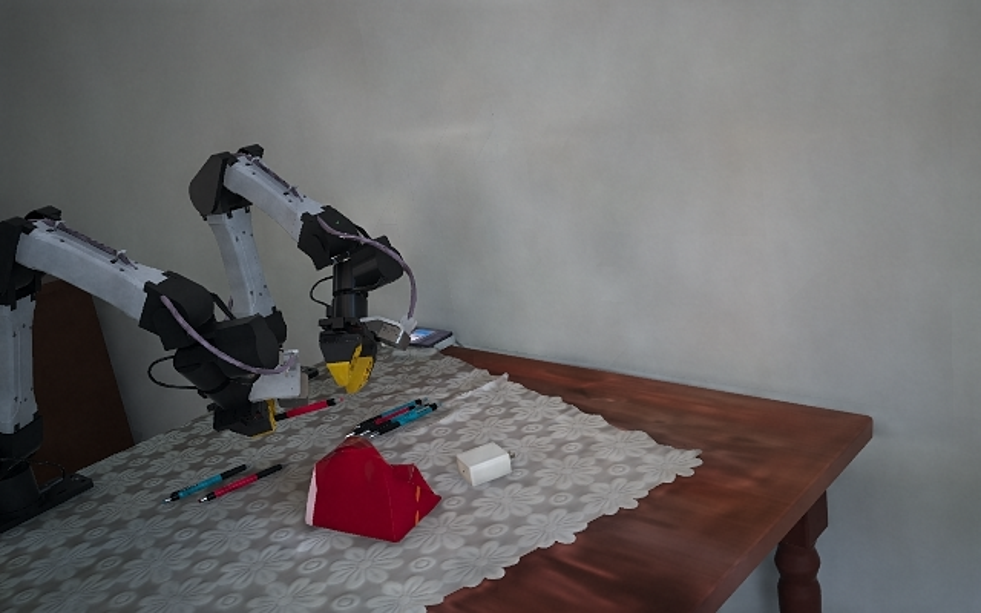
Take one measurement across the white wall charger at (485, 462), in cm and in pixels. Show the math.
Physical span ~ 8.1 cm
Edges: (458, 472), (512, 453)
Apparent span = sqrt((512 - 458)**2 + (472 - 453)**2) = 57 px
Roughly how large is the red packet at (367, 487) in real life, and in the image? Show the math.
Physical span ~ 16.7 cm
Edges: (312, 476), (438, 503)
Apparent span = sqrt((438 - 312)**2 + (503 - 476)**2) = 129 px
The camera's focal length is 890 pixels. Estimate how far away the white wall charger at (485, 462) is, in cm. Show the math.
Depth = focal length * physical span / apparent span = 890 * 8.1 / 57 = 126.5 cm
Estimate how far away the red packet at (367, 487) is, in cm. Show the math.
Depth = focal length * physical span / apparent span = 890 * 16.7 / 129 = 115.2 cm
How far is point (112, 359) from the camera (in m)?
2.822
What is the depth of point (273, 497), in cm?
123.5
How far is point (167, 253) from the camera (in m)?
2.393
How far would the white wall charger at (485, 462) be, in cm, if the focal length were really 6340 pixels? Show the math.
Depth = focal length * physical span / apparent span = 6340 * 8.1 / 57 = 900.9 cm
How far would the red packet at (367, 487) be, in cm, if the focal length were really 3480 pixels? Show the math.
Depth = focal length * physical span / apparent span = 3480 * 16.7 / 129 = 450.5 cm
